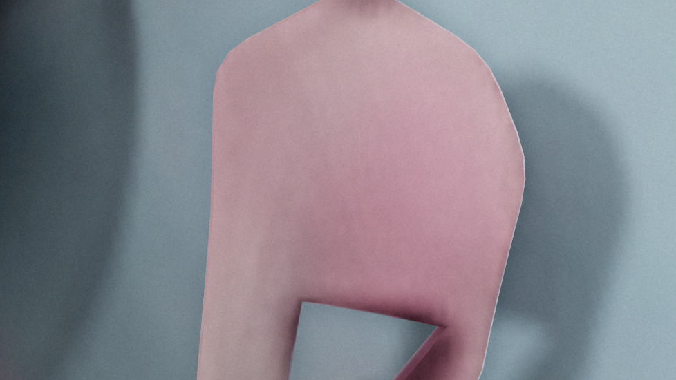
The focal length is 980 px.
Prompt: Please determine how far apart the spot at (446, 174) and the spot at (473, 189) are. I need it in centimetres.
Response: 0.3 cm

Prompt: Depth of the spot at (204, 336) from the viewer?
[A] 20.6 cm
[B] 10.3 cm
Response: [B]

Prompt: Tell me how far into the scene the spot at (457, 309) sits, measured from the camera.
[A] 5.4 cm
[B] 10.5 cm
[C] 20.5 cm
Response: [B]

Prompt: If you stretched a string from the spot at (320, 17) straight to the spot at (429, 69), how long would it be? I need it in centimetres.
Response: 1.3 cm

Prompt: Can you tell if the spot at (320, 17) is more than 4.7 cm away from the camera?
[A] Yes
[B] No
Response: [A]

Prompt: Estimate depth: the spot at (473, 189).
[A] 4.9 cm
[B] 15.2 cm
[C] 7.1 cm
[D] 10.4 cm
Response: [D]

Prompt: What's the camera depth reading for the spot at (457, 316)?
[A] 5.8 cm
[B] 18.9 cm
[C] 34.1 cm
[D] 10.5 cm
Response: [D]

